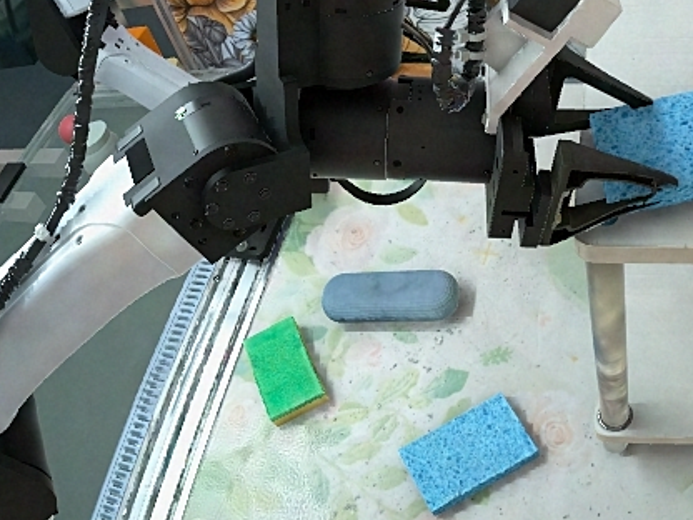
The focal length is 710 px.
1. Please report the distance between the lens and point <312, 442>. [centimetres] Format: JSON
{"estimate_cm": 74.9}
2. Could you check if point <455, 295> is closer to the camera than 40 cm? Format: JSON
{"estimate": false}
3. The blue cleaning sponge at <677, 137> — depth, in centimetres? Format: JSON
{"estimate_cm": 36.5}
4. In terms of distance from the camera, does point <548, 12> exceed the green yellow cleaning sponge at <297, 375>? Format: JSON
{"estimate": false}
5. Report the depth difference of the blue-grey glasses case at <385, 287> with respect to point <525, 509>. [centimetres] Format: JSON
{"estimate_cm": 16.5}
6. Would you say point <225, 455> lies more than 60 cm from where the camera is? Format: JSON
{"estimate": true}
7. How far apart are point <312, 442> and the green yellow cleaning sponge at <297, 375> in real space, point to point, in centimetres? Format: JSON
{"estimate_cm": 7.6}
